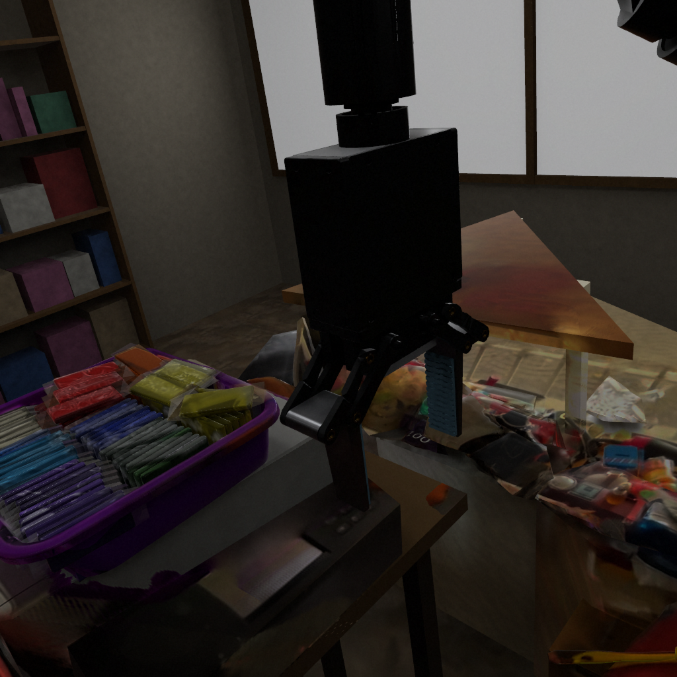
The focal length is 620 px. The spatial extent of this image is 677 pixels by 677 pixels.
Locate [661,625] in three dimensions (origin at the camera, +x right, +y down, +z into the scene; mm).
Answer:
(558, 496, 1071)

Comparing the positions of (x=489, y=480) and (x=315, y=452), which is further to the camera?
(x=489, y=480)

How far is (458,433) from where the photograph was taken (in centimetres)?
42.6

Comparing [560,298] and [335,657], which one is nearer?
[335,657]

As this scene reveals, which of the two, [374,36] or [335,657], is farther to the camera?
[335,657]

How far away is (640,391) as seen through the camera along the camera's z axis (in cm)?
171.8

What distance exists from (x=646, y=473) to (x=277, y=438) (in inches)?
42.96

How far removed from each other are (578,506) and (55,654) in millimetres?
1041

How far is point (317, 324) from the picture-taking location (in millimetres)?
339

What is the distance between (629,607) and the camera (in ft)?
4.02

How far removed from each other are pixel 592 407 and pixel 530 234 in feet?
1.62

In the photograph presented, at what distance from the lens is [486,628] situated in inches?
67.16

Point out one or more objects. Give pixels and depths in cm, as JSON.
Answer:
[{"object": "red packet", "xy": [76, 404], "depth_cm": 62.4}, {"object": "light blue packet", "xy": [29, 460], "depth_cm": 56.0}, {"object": "yellow packet", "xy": [145, 385], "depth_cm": 64.5}, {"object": "purple tray", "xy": [207, 478], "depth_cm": 55.0}]

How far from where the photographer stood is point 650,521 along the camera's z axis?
115.1cm

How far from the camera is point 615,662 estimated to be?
1069 mm

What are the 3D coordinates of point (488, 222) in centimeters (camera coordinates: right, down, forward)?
(45.4, -35.2, 188.1)

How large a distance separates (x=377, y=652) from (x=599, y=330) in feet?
3.70

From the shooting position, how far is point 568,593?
135.3 centimetres
